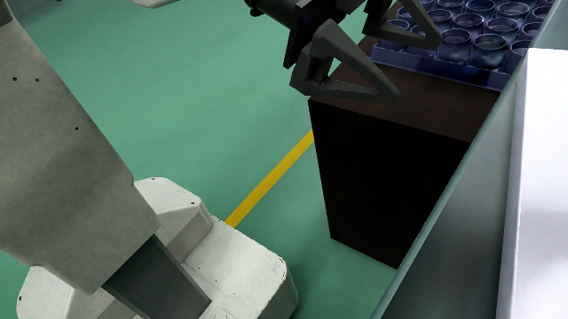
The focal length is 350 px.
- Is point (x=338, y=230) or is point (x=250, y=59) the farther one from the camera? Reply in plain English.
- Point (x=250, y=59).
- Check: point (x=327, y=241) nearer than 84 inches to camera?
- yes
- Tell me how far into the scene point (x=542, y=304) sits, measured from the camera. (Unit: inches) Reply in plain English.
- 8.7 inches from the camera.
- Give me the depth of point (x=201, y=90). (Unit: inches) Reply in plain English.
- Looks like 78.9 inches.
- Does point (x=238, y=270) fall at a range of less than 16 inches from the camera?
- no
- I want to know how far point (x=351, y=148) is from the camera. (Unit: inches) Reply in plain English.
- The depth is 32.2 inches.
